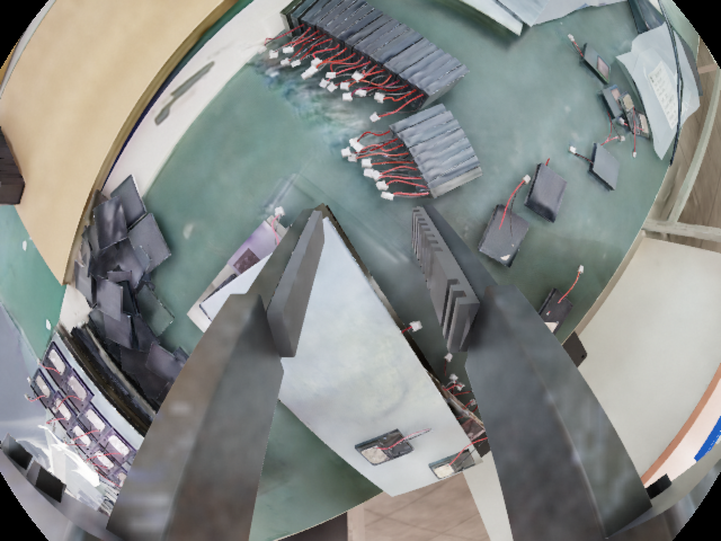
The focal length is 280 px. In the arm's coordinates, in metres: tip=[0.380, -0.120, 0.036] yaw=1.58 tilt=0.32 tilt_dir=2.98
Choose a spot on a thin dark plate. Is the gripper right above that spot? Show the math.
Thin dark plate: pixel (80, 280)
Spot straight below the gripper: (360, 218)
Error right in the picture ≈ -0.223 m
Error up in the picture ≈ -0.026 m
Picture right, in the arm's axes = (cos(yaw), sin(yaw)) = (cos(1.58), sin(1.58)) = (-0.009, 1.000)
Picture up, in the arm's axes = (-sin(yaw), cos(yaw)) = (-1.000, -0.009)
Move = error right × picture right + error up × picture up = -0.223 × (-0.009, 1.000) + (-0.026) × (-1.000, -0.009) = (0.028, -0.223) m
Goal = tip + move = (0.380, -0.120) + (0.028, -0.223) = (0.408, -0.343) m
Length of the move = √(0.028² + (-0.223)²) = 0.225 m
Lined up (within 0.02 m)? 0.225 ≥ 0.02, so no
